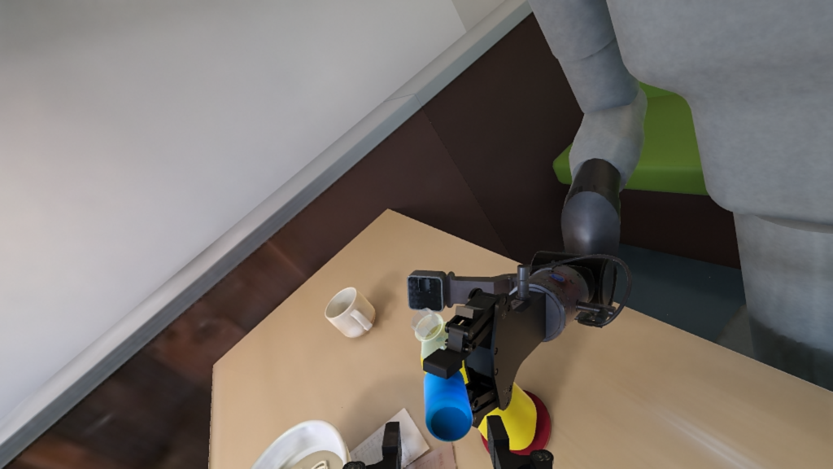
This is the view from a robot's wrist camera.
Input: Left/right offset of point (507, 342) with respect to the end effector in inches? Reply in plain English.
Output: Laterally, point (507, 342) lies away from the gripper tips by 2.1 inches to the right.
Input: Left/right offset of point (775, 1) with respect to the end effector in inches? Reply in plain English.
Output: Laterally, point (775, 1) lies away from the gripper tips by 8.0 inches to the right.
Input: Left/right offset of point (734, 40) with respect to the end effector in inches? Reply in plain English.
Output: Laterally, point (734, 40) lies away from the gripper tips by 8.0 inches to the right.
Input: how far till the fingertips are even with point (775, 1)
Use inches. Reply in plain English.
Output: Ignoring sideways offset, point (775, 1) is ahead of the fingertips along the tool axis by 2.8 inches.
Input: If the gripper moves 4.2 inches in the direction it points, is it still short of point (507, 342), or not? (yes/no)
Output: no
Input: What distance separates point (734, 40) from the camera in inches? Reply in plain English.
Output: Measured from the camera, point (734, 40) is 9.5 inches away.
